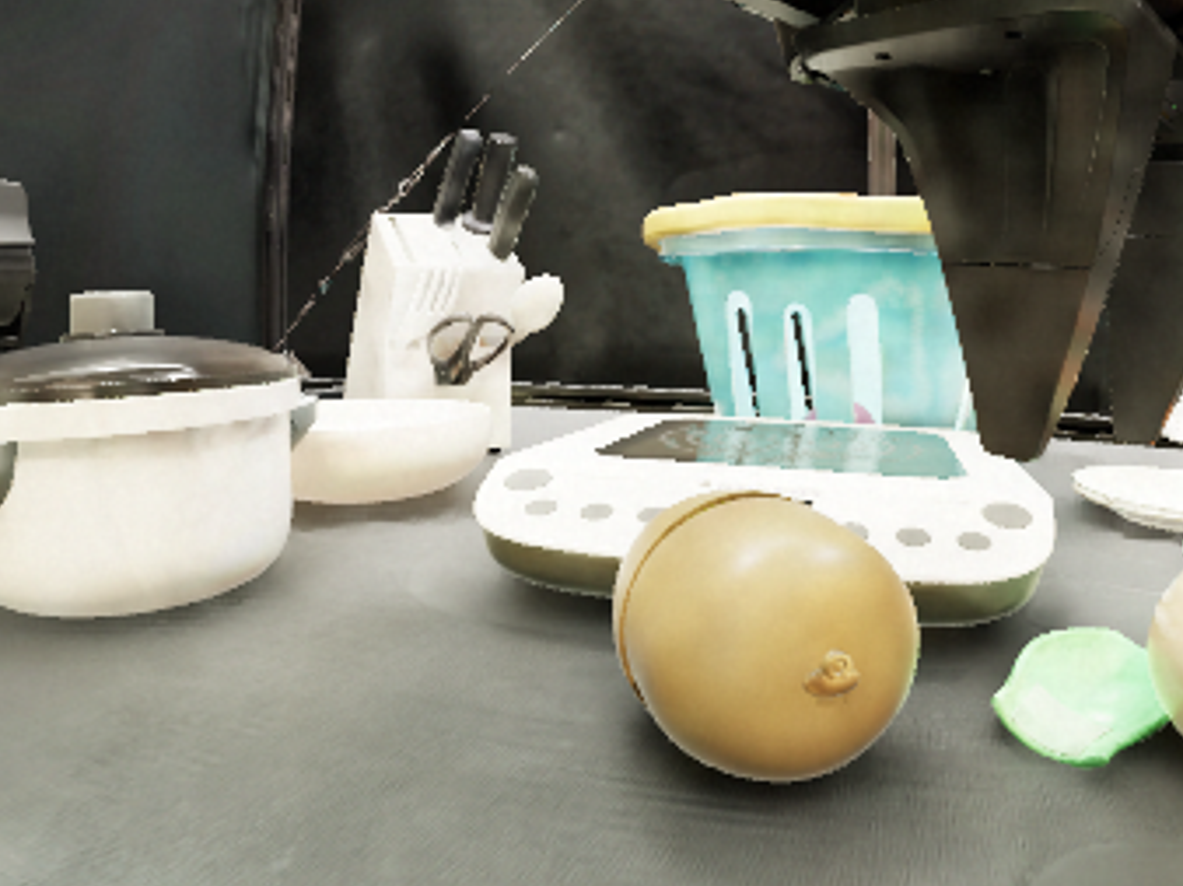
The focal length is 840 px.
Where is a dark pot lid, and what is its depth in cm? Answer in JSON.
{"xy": [99, 362], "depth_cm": 17.4}
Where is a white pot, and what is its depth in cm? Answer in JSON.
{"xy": [187, 520], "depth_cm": 19.0}
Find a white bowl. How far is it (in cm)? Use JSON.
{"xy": [421, 450], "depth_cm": 30.5}
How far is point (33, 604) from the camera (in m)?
0.176
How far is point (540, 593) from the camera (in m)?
0.228
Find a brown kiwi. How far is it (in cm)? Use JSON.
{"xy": [750, 667], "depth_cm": 11.1}
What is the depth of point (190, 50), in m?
0.663
